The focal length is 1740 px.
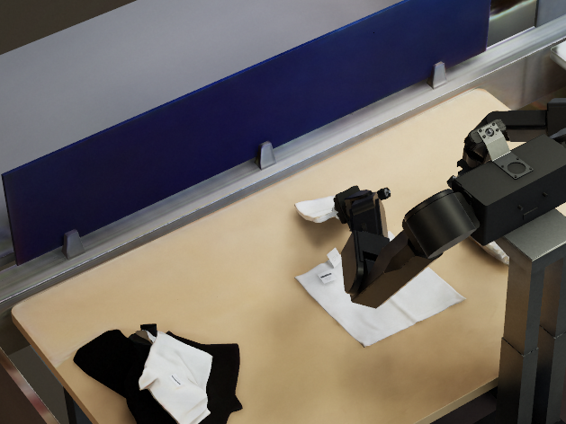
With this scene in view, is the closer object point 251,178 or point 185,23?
point 251,178

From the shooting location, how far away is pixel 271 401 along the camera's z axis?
13.243ft

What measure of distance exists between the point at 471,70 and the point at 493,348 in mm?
1016

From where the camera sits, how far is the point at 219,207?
4543mm

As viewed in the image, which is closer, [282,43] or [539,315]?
[539,315]

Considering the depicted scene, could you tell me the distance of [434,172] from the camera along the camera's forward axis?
4.63m

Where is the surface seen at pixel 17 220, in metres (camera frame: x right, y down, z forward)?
(-0.638, 0.021, 4.176)

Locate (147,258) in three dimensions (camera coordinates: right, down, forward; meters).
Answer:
(-0.345, 0.118, 4.411)

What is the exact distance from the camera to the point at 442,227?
143.12 inches

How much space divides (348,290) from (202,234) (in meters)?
0.62

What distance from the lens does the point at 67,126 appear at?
472.0 cm

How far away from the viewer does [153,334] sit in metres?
4.11

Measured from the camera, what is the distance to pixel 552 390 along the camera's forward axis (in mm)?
4065

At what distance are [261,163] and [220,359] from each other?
0.65 m

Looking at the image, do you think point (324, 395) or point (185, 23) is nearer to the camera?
point (324, 395)

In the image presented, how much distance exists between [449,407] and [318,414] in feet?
1.00

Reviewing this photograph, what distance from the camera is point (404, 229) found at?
147.39 inches
